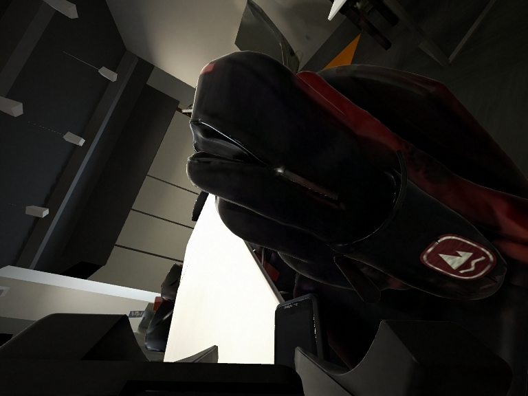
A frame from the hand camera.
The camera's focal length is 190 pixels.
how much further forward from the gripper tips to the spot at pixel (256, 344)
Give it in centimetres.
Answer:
12.6 cm along the approach axis.
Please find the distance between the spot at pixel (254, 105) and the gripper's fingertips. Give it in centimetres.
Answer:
Distance is 19.9 cm.
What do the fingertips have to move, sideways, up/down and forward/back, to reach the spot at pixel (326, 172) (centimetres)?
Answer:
Move the gripper 7.7 cm to the right, 11.3 cm up and 11.5 cm forward.
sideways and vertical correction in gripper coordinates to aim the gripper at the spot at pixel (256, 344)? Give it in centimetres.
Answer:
The alignment correction needed for the spot at pixel (256, 344) in the gripper's frame is 0.6 cm to the left and 14.1 cm down.
